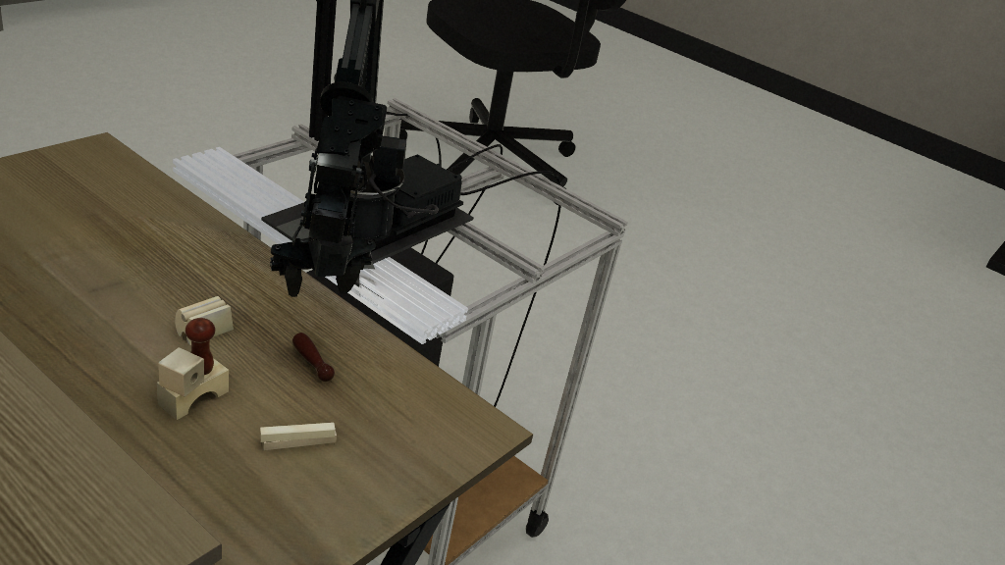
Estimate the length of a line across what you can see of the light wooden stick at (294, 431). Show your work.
True span ≈ 6.9 cm
Opposite edges: (260, 434), (334, 429)
Apparent span = √((334 - 260)² + (434 - 429)²) = 74 px
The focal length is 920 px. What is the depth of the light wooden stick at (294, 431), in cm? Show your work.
Distance = focal length · true span / apparent span = 920 · 6.9 / 74 = 85.8 cm
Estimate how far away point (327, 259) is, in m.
0.860
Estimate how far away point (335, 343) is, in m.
1.024
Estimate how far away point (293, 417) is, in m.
0.918
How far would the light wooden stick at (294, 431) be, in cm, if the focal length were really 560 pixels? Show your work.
Distance = focal length · true span / apparent span = 560 · 6.9 / 74 = 52.2 cm
